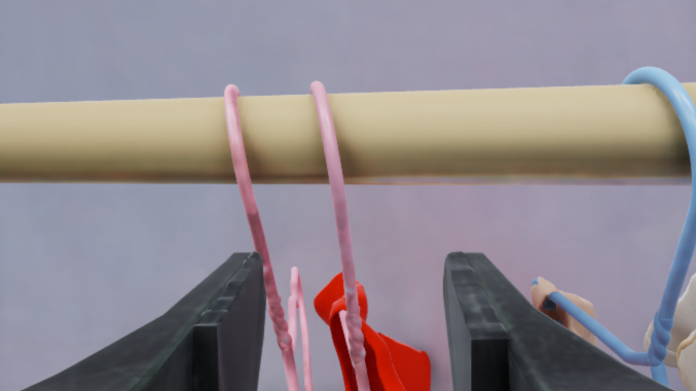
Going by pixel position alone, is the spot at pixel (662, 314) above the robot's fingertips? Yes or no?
No.
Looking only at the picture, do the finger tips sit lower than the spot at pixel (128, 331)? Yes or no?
No.
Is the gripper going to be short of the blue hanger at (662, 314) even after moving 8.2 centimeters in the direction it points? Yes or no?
No.
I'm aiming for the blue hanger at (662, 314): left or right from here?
Right.
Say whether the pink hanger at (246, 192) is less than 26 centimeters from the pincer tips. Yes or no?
Yes.
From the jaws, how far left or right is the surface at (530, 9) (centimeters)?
Right 10.3 centimeters.
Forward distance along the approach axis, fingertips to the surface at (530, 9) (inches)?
13.7 inches.
